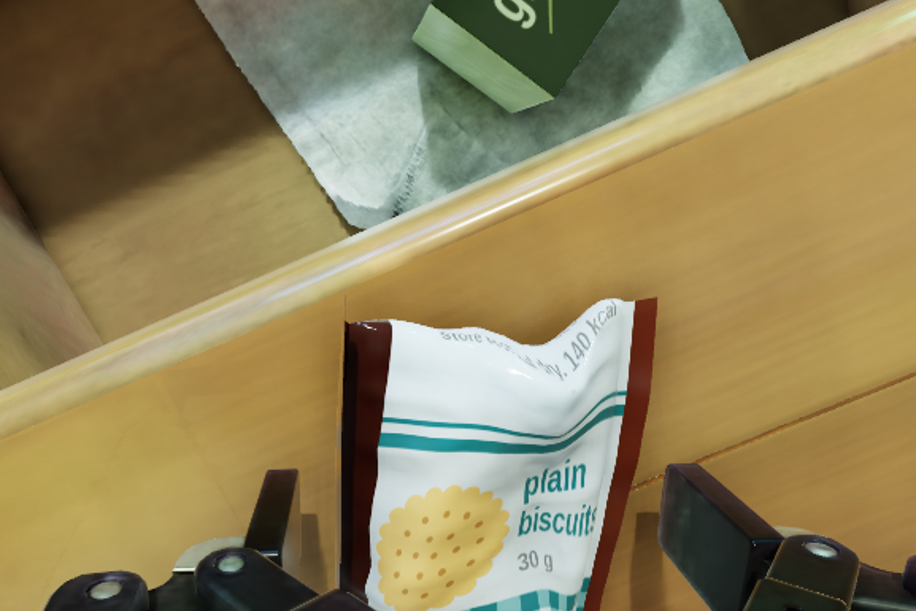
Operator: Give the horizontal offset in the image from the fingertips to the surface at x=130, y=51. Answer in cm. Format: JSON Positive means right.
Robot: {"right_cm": -14.9}
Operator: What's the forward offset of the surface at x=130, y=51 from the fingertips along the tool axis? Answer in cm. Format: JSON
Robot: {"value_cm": 24.9}
